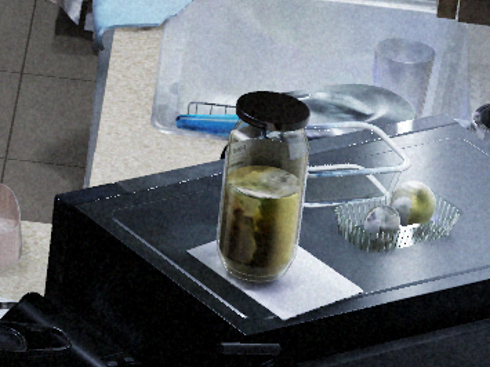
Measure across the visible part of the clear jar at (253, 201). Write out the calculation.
Actual size ≈ 8.2 cm
Opposite edges: (220, 197), (302, 207)
Size in the image = √((302 − 220)² + (207 − 197)²) = 83 px
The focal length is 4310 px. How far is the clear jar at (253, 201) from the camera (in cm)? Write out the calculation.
Distance = focal length × actual size / size in the image = 4310 × 8.2 / 83 = 425.8 cm
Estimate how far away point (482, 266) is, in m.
4.453
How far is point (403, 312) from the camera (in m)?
4.387
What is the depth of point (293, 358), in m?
4.331
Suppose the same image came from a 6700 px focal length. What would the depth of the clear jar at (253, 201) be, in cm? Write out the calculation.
Distance = focal length × actual size / size in the image = 6700 × 8.2 / 83 = 661.9 cm
